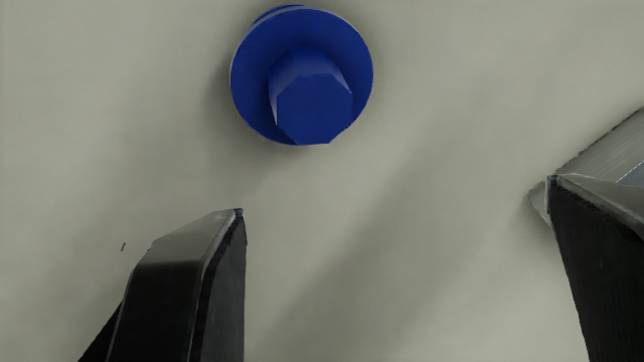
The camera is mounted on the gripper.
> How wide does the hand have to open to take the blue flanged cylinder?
2.3 centimeters
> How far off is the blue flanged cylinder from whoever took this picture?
11.7 centimeters
